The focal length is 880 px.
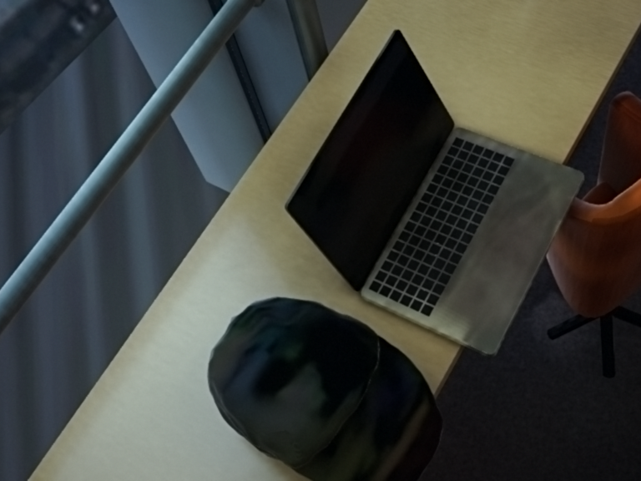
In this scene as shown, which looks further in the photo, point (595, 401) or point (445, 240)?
point (595, 401)

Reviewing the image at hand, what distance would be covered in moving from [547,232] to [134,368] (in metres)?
0.663

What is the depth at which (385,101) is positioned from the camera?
1.318m

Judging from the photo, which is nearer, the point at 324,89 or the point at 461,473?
the point at 324,89

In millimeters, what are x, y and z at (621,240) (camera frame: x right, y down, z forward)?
(459, -1, 1335)

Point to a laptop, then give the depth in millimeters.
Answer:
[509, 215], 1352 millimeters

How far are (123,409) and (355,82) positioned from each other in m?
0.672

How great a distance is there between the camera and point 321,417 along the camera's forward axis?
3.722ft

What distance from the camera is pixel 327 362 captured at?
45.55 inches

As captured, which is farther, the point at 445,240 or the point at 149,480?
the point at 445,240

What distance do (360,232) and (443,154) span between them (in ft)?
0.693

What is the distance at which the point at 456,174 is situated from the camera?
4.592ft

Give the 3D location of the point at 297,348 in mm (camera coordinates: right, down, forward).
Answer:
(-30, 143, 1169)

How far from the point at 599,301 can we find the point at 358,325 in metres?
0.581

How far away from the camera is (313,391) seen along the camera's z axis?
1.144m

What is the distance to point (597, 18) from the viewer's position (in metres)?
1.513

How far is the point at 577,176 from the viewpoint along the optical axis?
1.363 m

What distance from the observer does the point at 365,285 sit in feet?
4.390
